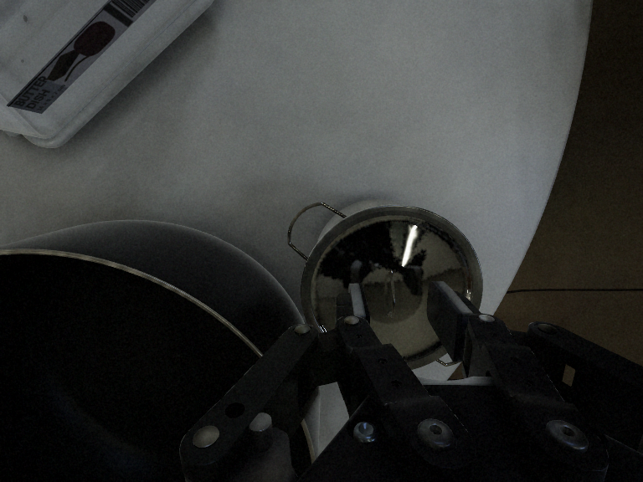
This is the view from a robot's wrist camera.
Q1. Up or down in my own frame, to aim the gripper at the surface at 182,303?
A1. down

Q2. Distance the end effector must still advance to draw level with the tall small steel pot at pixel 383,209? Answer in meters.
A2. 0.010 meters

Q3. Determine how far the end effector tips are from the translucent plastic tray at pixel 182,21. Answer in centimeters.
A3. 19.7 centimeters

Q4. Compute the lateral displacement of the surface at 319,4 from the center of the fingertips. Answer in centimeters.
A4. 4.1 centimeters to the left

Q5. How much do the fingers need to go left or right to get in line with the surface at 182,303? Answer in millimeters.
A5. 148 millimeters to the left

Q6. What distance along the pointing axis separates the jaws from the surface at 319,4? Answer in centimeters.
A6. 7.9 centimeters

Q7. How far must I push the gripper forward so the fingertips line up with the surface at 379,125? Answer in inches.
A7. 3.1 inches

